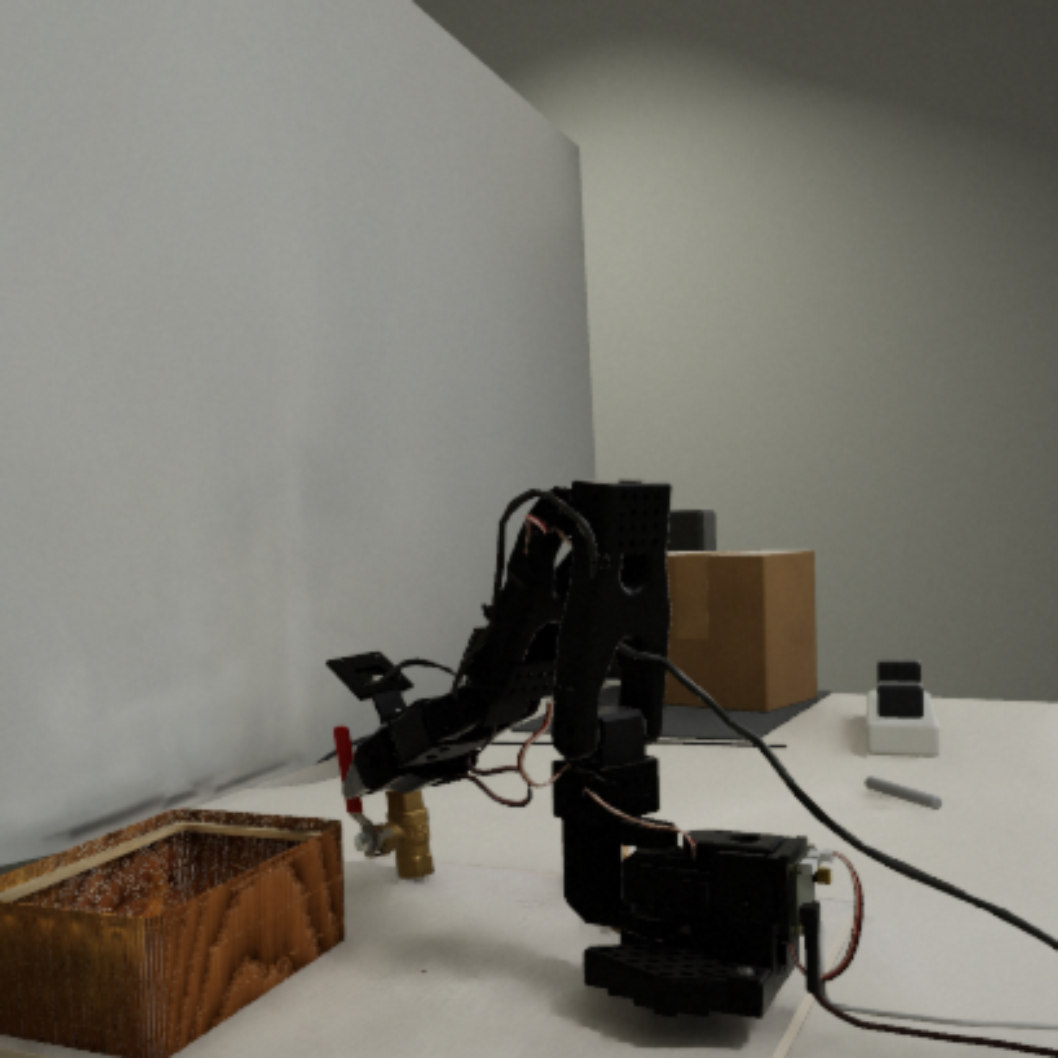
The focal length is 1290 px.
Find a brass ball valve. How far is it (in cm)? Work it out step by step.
Position in the image: (412, 810)
Edge pixels: (354, 842), (428, 828)
Apparent span = √((428 − 354)² + (842 − 828)²) = 75 px
True span ≈ 5.4 cm
Depth = focal length × true span ÷ apparent span = 1290 × 5.4 ÷ 75 = 92.9 cm
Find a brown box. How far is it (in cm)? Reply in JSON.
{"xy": [182, 940], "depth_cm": 61.1}
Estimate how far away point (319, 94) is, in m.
1.53
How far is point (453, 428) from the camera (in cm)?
186.9
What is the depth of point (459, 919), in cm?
79.8
